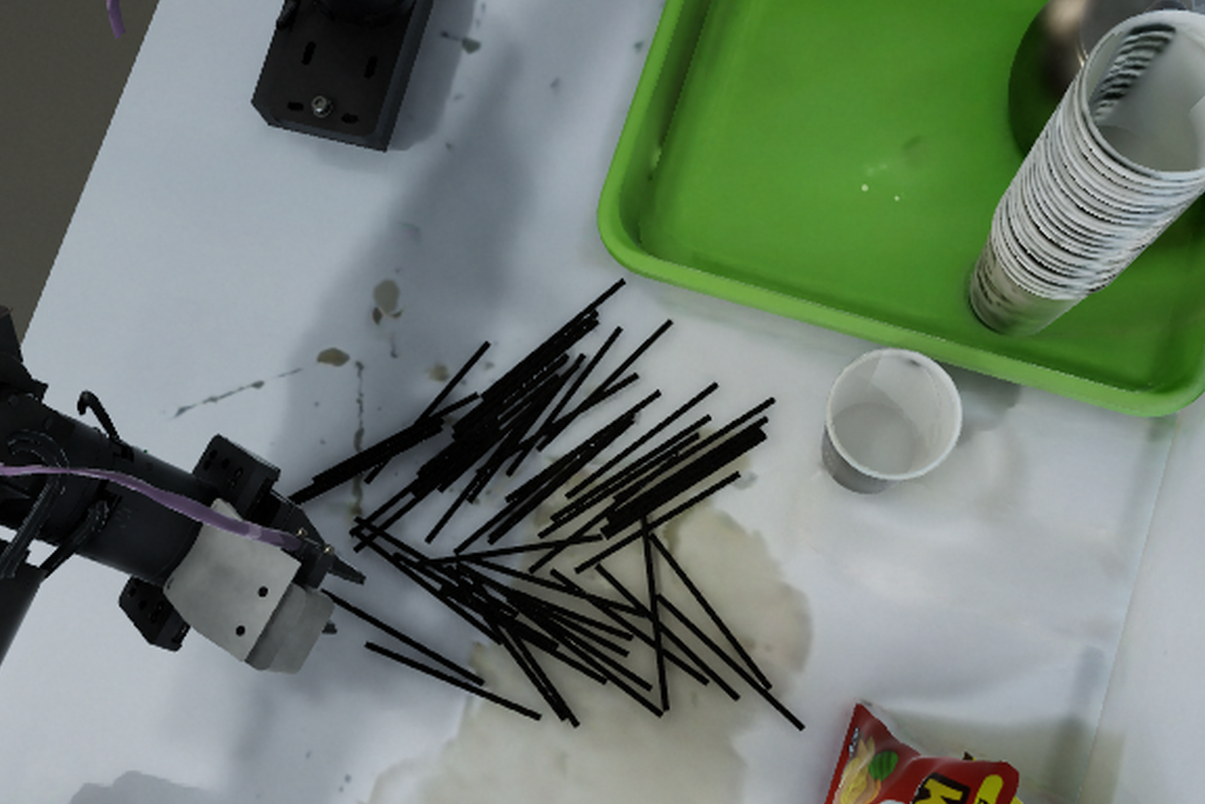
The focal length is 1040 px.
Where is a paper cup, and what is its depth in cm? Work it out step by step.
Location: (890, 428)
Edge pixels: (822, 444), (955, 388)
Span in pixels = √((955 − 822)² + (444 − 388)²) = 144 px
True span ≈ 8.2 cm
Distance from the camera = focal length × true span / span in pixels = 1040 × 8.2 / 144 = 59.2 cm
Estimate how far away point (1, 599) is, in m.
0.439
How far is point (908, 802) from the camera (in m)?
0.511
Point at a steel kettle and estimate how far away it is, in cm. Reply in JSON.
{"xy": [1042, 78], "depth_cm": 57.7}
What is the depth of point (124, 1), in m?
1.530
